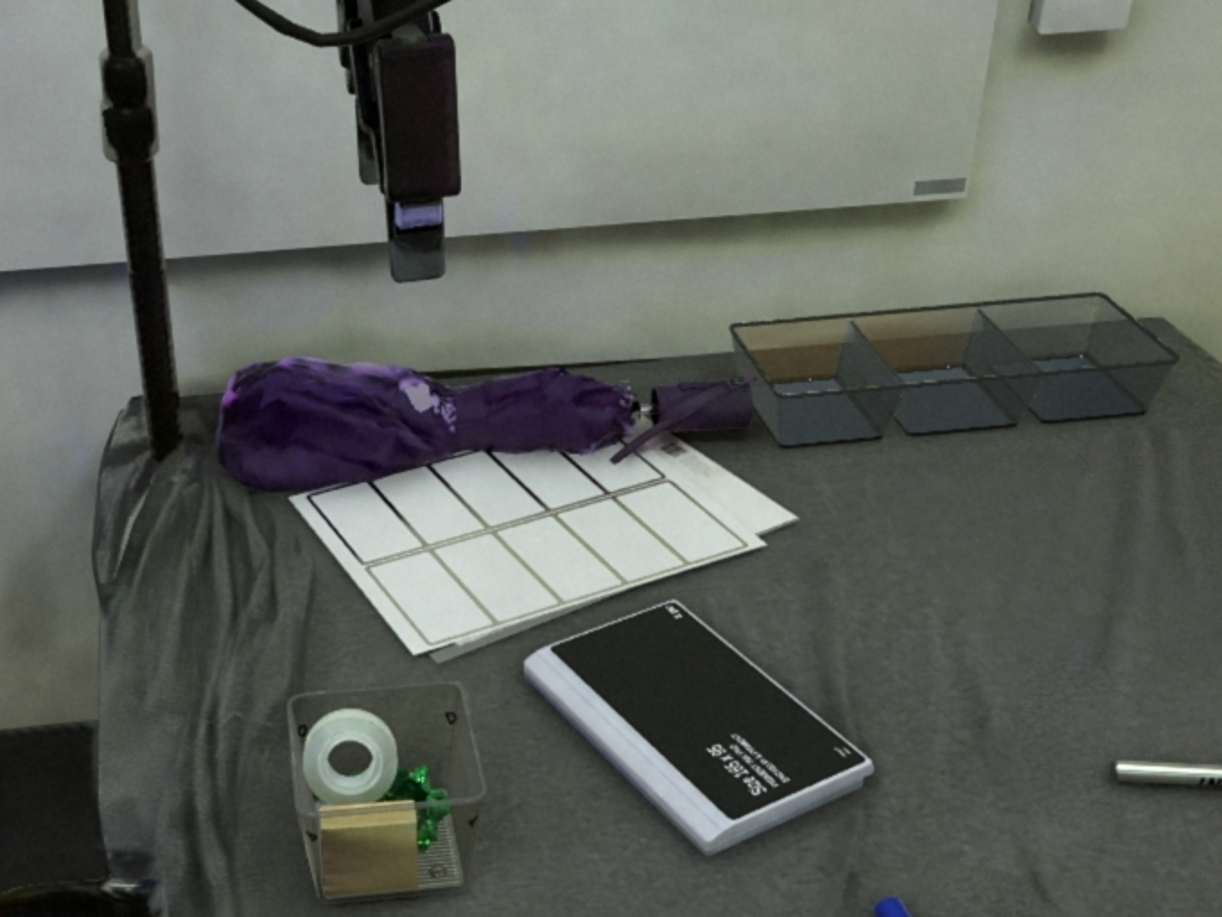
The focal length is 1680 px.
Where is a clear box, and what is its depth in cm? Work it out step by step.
Position in the image: (440, 849)
Edges: (379, 687), (400, 896)
Apparent span = √((400 − 379)² + (896 − 687)²) = 210 px
Real span ≈ 11.6 cm
Distance from the camera = focal length × real span ÷ apparent span = 1680 × 11.6 ÷ 210 = 92.8 cm
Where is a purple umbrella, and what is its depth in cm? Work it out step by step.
Position in the image: (318, 445)
Edges: (217, 430), (749, 387)
Apparent span = √((749 − 217)² + (430 − 387)²) = 534 px
Real span ≈ 41.3 cm
Distance from the camera = focal length × real span ÷ apparent span = 1680 × 41.3 ÷ 534 = 129.9 cm
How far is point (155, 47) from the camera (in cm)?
123.1
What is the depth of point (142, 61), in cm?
112.9
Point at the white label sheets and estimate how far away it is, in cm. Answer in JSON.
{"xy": [616, 533], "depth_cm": 120.7}
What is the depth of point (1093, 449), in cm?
130.3
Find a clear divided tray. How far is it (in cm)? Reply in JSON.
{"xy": [973, 366], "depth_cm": 140.0}
